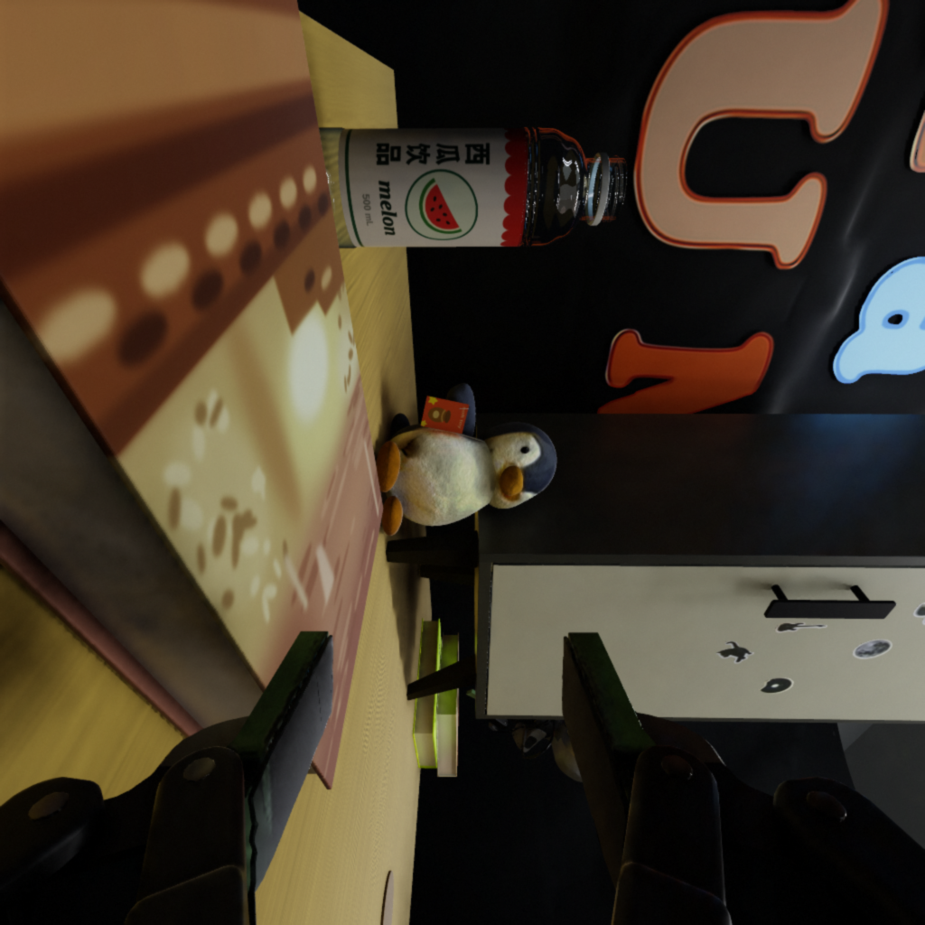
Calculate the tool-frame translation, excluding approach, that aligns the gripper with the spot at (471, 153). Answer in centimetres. The alignment correction needed for the spot at (471, 153) in the tool frame is 0.9 centimetres to the right and 19.8 centimetres up.
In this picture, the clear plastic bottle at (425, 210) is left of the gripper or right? To center on the clear plastic bottle at (425, 210), the arm must translate left.
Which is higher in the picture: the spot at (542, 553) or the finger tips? In the picture, the spot at (542, 553) appears higher than the finger tips.
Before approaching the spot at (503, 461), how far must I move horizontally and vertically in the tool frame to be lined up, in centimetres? In the tool frame, pointing the fingers straight at the spot at (503, 461) calls for a shift of 5.2 centimetres to the right and 2.7 centimetres down.
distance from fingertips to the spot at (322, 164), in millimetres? From the fingertips, the distance to the spot at (322, 164) comes to 195 millimetres.
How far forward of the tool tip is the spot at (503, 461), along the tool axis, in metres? Along the gripper's pointing direction, the spot at (503, 461) lies ahead of the fingertips by 0.430 metres.
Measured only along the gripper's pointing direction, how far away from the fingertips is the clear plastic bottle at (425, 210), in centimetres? To be level with the clear plastic bottle at (425, 210), the gripper must still advance 19.1 centimetres.
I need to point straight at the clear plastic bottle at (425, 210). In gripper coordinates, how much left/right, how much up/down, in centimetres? To center the clear plastic bottle at (425, 210) on the tool axis, the gripper moves 1.8 centimetres to the left and 16.9 centimetres up.
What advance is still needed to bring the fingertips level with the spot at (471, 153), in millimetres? The remaining forward travel before the fingers are even with the spot at (471, 153) is 186 millimetres.
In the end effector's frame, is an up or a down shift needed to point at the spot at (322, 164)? In the gripper's frame, pointing straight at the spot at (322, 164) requires the gripper to move up.
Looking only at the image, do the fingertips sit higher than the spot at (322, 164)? No.
